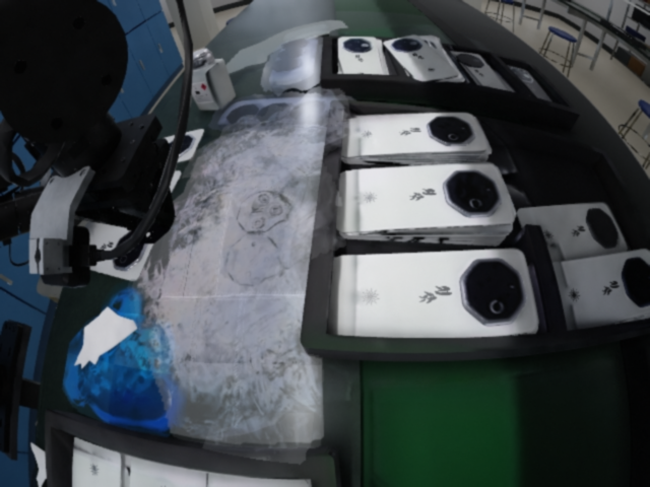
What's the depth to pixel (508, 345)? 17.7 centimetres, roughly.
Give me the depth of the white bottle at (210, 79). Maybe 38.0 centimetres.
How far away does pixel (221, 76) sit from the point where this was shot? It's 40.0 centimetres away.
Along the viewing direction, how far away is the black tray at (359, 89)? It's about 39.1 centimetres away.
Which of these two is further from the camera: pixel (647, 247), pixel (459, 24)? Farther: pixel (459, 24)
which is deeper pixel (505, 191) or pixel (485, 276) Pixel (505, 191) is more distant.
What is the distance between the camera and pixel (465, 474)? Around 16.6 centimetres.
